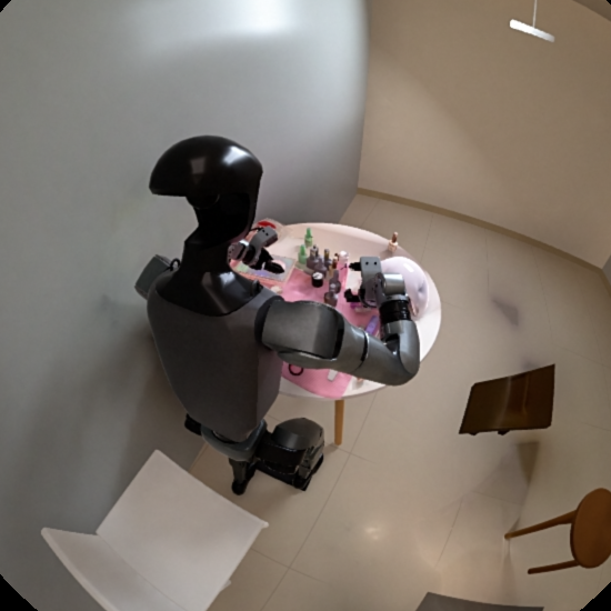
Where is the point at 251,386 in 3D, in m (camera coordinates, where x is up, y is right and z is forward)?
(-0.109, -0.072, 0.373)

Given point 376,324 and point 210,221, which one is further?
point 376,324

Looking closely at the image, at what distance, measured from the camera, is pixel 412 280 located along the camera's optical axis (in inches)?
28.39

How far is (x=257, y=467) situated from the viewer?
1142 mm

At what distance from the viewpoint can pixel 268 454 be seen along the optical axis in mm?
582

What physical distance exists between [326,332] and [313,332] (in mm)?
16

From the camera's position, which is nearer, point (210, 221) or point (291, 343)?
point (291, 343)

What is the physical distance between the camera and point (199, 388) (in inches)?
16.14

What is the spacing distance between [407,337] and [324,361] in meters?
0.182

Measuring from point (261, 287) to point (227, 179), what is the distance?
161 millimetres

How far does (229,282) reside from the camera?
1.160 ft

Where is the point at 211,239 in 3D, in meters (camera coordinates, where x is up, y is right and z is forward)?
(0.087, -0.125, 0.362)

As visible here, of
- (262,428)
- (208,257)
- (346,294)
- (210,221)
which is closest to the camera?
(208,257)

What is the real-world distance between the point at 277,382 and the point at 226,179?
0.324 m

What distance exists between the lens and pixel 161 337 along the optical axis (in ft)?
1.261

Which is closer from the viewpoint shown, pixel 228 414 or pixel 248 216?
pixel 248 216

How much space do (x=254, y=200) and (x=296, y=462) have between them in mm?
554

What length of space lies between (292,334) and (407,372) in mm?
212

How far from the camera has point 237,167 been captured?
0.283 metres

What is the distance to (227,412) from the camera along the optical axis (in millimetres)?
415

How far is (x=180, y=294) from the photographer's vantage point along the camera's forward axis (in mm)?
340

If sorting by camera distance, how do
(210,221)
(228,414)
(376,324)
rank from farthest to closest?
(376,324), (228,414), (210,221)

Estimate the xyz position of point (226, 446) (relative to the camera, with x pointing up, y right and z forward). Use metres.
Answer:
(-0.298, -0.168, 0.545)
